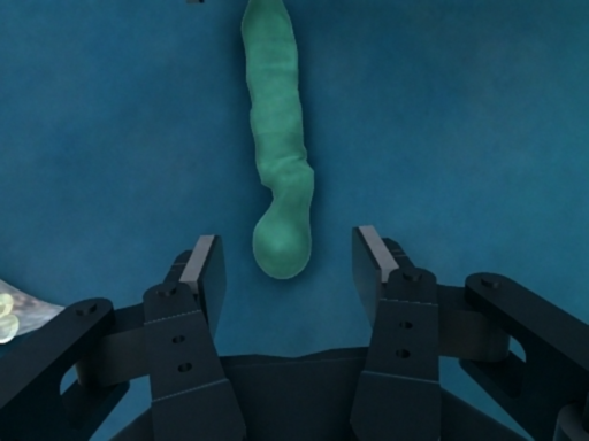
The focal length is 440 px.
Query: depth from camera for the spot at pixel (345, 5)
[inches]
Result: 8.3 inches
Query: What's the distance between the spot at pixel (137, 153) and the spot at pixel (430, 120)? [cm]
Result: 13.7 centimetres
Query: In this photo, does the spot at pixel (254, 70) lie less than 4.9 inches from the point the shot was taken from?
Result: no
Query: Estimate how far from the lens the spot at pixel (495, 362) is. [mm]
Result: 110 millimetres
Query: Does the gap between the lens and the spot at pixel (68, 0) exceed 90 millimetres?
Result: yes
